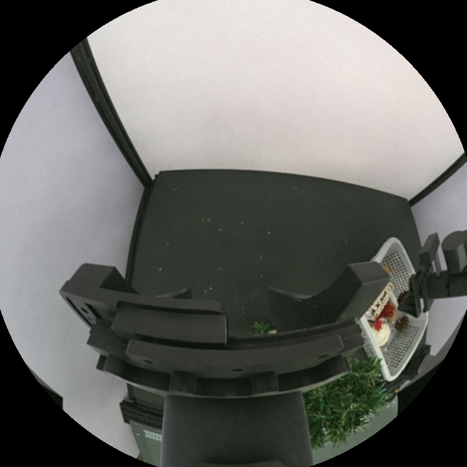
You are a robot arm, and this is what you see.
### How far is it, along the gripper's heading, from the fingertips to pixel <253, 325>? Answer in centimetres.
That'd be 8.2 cm.

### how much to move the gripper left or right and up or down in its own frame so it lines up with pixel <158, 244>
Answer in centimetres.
The alignment correction needed for pixel <158, 244> in gripper coordinates is 18.3 cm to the left and 10.5 cm down.

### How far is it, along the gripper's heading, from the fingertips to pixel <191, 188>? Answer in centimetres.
That'd be 36.6 cm.

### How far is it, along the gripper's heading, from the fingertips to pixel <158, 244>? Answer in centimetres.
That'd be 23.4 cm.

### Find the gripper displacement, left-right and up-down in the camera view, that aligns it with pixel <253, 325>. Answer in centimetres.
5.1 cm to the right and 22.8 cm down, then it's aligned.

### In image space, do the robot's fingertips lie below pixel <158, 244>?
Yes.

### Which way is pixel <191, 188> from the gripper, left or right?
Left, that's it.

